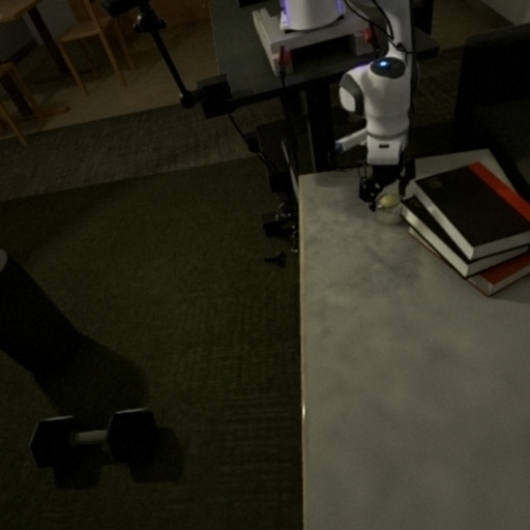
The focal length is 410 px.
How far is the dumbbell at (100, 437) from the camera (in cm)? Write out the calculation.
Physical size ≈ 35.3 cm
Opposite edges: (29, 445), (157, 432)
Apparent size = √((157 − 29)² + (445 − 432)²) = 129 px
Depth = focal length × physical size / apparent size = 410 × 35.3 / 129 = 112.2 cm
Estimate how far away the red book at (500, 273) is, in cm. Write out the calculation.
Physical size ≈ 4.9 cm
Opposite edges: (497, 266), (506, 287)
Apparent size = √((506 − 497)² + (287 − 266)²) = 23 px
Depth = focal length × physical size / apparent size = 410 × 4.9 / 23 = 87.3 cm
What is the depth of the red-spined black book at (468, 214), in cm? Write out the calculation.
Physical size ≈ 17.0 cm
Opposite edges: (445, 234), (506, 184)
Apparent size = √((506 − 445)² + (234 − 184)²) = 79 px
Depth = focal length × physical size / apparent size = 410 × 17.0 / 79 = 88.2 cm
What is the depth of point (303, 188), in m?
1.216
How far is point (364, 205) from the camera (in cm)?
110.8
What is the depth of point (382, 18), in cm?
132.4
